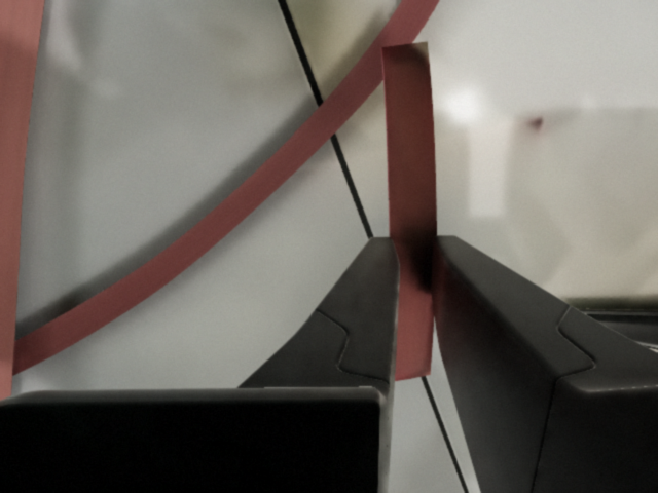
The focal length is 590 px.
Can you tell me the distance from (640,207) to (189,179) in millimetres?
125

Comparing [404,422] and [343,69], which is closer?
[343,69]

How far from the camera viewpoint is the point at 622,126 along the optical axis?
15.7 cm

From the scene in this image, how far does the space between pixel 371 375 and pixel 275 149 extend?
0.361 feet

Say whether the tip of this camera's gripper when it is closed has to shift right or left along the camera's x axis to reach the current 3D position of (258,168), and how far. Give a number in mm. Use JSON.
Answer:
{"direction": "left", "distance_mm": 33}

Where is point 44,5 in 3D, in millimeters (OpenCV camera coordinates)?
(-74, -63, 154)

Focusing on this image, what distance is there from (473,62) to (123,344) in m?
0.130

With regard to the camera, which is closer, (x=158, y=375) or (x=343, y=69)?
(x=343, y=69)

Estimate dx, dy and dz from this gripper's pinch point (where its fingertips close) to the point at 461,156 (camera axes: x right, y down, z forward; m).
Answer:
(0.021, -0.028, 0.049)

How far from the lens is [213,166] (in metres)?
0.165

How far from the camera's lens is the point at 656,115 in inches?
6.13

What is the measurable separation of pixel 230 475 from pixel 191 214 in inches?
5.32

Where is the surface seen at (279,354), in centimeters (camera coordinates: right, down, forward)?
(-0.6, 1.2, 6.6)

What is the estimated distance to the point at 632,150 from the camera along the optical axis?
6.24 inches

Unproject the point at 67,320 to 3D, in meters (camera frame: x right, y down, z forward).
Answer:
(-0.077, 0.022, 0.175)

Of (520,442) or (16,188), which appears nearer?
(520,442)

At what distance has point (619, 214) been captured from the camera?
0.164 meters

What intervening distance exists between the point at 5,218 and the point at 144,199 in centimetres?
3.7

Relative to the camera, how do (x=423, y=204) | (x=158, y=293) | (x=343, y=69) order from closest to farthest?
(x=423, y=204) → (x=343, y=69) → (x=158, y=293)

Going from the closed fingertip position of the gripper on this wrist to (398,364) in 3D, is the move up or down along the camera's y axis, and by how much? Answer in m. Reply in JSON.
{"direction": "down", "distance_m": 0.020}

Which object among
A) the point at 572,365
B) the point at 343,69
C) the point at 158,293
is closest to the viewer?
the point at 572,365

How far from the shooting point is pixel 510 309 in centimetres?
7.7

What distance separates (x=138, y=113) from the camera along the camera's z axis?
161 millimetres

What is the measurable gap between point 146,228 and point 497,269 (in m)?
0.112

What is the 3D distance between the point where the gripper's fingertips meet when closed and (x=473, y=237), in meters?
0.061

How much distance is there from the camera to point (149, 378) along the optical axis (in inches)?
7.28

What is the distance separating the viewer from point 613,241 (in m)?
0.166
